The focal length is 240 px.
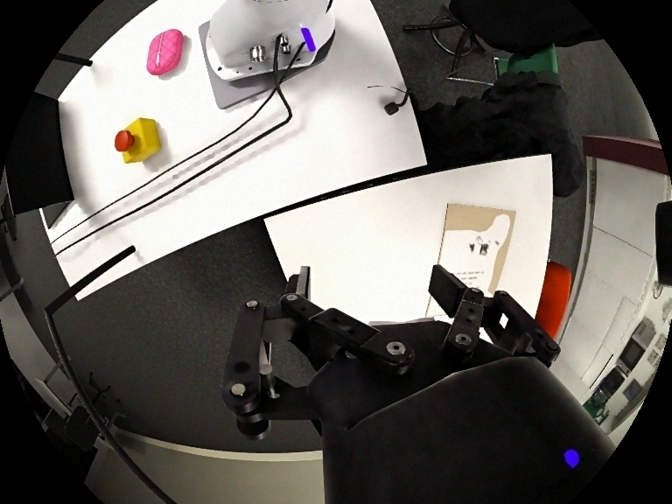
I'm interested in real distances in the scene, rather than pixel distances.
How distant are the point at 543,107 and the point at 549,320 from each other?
838mm

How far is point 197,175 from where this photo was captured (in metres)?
0.36

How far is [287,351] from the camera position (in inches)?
60.27

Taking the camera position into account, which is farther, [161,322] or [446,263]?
[161,322]

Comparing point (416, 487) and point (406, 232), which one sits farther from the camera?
point (406, 232)

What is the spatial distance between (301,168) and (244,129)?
0.13 m

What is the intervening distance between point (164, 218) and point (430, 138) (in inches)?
41.67

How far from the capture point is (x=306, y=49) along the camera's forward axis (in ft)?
0.89

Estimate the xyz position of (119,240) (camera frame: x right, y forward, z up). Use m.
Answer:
(-0.533, 0.407, 0.029)

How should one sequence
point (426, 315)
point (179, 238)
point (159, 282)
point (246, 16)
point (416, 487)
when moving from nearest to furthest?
point (416, 487), point (246, 16), point (179, 238), point (426, 315), point (159, 282)

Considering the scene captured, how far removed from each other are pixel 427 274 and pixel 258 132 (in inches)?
18.00

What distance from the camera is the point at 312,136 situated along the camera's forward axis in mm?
371

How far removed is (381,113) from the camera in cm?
36.1

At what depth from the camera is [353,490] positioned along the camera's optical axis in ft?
0.09

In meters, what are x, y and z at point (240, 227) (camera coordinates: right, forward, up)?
(-0.510, 1.182, 0.128)

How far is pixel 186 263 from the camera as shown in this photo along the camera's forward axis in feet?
4.06

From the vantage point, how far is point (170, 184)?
0.38 meters

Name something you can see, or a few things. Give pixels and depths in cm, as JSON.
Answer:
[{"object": "dark grey garment", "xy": [521, 87], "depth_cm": 40.2}, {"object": "stop button box", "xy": [138, 135], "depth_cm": 28.4}, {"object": "pink pouch", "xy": [159, 64], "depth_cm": 24.9}]
